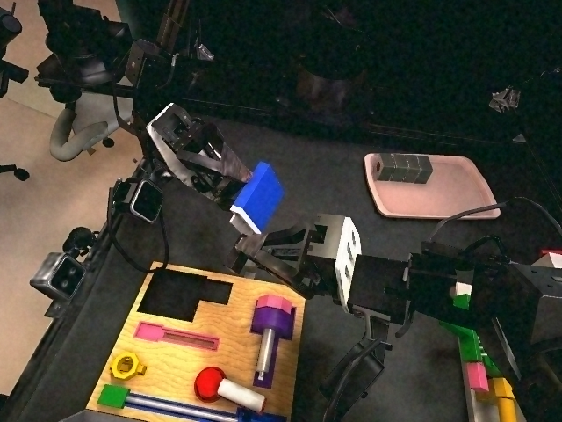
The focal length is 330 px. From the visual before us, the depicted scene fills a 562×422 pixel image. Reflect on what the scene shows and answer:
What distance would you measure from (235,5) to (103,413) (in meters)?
0.754

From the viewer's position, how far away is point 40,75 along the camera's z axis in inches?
26.98

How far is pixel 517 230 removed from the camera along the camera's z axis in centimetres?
55.3

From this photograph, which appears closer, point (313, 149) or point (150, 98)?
point (150, 98)

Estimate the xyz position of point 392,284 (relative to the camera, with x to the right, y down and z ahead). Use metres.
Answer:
(0.091, 0.060, 0.267)

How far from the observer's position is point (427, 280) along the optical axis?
0.262 metres

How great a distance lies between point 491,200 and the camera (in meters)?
0.575

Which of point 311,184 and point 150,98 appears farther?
point 311,184

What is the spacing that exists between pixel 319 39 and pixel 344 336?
0.516 meters

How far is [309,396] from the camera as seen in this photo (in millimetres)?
378

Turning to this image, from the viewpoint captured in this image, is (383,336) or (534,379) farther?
(383,336)

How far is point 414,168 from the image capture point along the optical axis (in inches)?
22.56

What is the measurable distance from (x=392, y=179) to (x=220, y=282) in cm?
36.1

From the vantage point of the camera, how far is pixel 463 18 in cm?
65.7

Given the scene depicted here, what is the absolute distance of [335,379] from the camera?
23.5 cm

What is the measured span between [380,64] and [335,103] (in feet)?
0.818

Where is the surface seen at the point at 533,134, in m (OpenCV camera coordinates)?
(0.538, -0.164, 0.694)

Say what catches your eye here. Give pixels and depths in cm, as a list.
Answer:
- long rod (133,398): 34.5 cm
- yellow cylinder (506,403): 33.6 cm
- crank (214,384): 34.6 cm
- pink toothed strip (480,375): 32.2 cm
- nut (129,374): 34.8 cm
